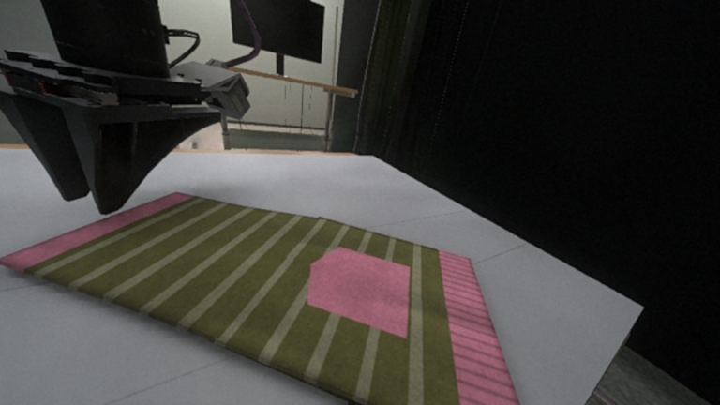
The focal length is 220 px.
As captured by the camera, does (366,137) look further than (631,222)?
Yes

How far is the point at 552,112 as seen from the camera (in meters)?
0.832

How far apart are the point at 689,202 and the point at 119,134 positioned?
3.973 feet

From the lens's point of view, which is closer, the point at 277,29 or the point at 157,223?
the point at 157,223

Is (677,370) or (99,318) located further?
(677,370)

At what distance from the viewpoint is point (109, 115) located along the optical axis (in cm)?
13.7

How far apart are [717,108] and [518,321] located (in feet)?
3.120

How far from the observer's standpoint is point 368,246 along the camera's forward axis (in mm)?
208

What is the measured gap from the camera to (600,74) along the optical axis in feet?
2.336

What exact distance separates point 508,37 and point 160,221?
132.7 centimetres

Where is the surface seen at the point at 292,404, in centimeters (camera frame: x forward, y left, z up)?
(10.4, 3.3, -9.7)

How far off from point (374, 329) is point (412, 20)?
147.6 cm

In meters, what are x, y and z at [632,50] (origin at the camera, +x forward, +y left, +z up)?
(0.647, -0.815, 0.456)

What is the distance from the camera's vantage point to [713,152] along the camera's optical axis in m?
0.575

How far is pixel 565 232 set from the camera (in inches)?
33.29

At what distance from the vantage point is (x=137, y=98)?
171 mm

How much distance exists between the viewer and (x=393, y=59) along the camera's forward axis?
5.186ft
